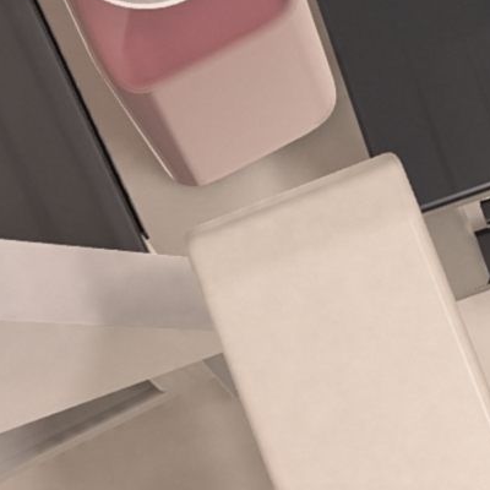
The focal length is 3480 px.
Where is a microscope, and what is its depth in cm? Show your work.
Position in the image: (306, 330)
Endpoints: (242, 404), (462, 318)
Size in the image = √((462 - 242)² + (404 - 318)²) = 236 px
Real size ≈ 3.5 cm
Depth = focal length × real size / size in the image = 3480 × 3.5 / 236 = 51.6 cm
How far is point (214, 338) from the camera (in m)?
0.717
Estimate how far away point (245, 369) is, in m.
0.521
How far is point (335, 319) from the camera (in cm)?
52.1
